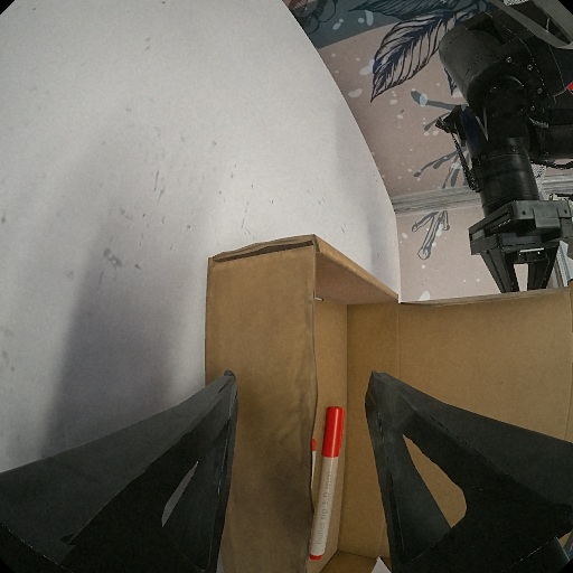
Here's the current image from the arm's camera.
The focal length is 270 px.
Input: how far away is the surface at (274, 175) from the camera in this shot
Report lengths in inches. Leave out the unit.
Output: 6.4
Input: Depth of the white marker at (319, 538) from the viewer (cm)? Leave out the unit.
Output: 14.5
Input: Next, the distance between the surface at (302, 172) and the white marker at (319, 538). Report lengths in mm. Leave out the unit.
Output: 287
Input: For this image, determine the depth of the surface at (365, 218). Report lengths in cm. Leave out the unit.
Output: 34.7
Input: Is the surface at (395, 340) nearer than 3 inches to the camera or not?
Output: No.
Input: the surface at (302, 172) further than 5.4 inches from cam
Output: Yes.
